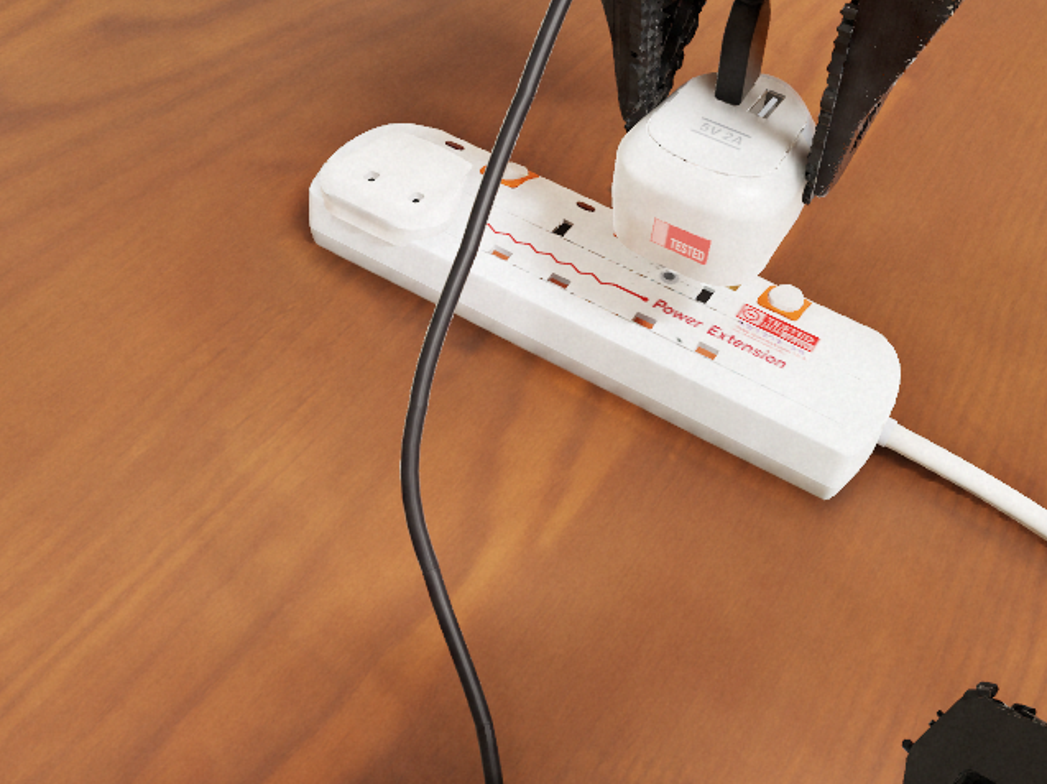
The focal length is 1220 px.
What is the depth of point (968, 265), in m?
0.474
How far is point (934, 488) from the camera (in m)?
0.393
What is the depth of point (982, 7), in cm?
61.8
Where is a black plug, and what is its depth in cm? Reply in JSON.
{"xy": [747, 68], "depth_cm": 32.7}
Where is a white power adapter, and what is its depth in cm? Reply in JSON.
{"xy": [709, 188], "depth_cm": 31.5}
